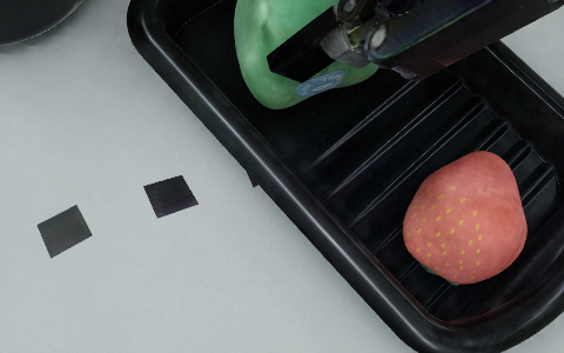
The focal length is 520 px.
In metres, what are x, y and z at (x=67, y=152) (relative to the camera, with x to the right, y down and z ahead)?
(-0.104, -0.012, 0.254)

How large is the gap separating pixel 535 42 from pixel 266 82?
0.18 meters

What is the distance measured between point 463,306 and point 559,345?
2.02 inches

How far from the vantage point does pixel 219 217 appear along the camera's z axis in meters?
0.25

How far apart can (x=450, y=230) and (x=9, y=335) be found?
0.626 feet

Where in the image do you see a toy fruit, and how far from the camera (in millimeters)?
(442, 228), 217 millimeters

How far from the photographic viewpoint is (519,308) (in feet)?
0.73

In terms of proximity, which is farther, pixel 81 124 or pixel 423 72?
pixel 81 124

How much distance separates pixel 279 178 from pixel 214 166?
0.05 meters

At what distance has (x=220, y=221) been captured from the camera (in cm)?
25.1

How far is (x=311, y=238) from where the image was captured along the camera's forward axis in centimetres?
22.6

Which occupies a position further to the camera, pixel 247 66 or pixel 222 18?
pixel 222 18

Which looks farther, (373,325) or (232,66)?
(232,66)

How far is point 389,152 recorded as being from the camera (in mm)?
274

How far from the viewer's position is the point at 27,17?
9.93 inches

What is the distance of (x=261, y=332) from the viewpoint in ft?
0.77

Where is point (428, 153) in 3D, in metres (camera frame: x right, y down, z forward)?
(0.077, -0.012, 0.276)

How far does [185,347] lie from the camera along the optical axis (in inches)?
8.99
